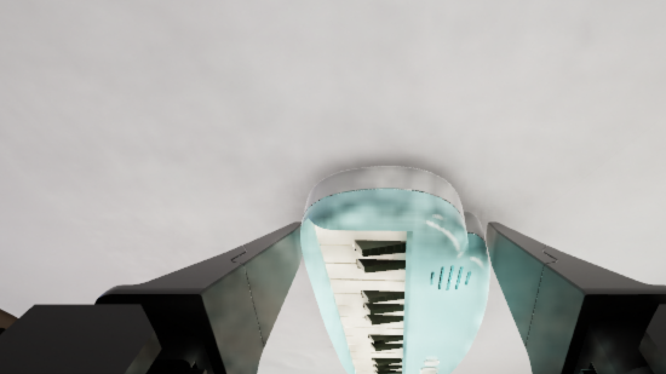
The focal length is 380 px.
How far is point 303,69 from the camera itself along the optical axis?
0.121 m

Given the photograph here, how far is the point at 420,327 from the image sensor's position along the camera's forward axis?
20.5 centimetres

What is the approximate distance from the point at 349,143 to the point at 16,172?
0.139m

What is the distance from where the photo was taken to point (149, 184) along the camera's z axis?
0.582ft

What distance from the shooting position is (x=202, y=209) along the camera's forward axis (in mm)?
188

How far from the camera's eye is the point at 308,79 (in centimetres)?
12.3

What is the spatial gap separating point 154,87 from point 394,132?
0.081 meters

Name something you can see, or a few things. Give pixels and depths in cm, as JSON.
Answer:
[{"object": "light blue toy keyboard", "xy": [396, 281], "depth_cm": 17.3}]

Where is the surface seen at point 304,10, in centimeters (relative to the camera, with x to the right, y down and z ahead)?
(-0.6, -4.9, 10.6)

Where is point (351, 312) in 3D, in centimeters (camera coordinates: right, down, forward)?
(1.4, 6.7, 20.7)

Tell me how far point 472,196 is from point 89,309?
5.18 inches

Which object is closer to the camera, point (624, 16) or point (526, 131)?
point (624, 16)

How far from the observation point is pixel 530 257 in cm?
11.3

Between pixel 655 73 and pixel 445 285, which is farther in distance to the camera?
pixel 445 285

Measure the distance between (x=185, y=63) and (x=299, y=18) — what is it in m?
0.041

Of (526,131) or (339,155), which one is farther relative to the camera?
(339,155)

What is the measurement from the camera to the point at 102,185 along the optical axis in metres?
0.182

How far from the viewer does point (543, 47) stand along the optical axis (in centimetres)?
10.1
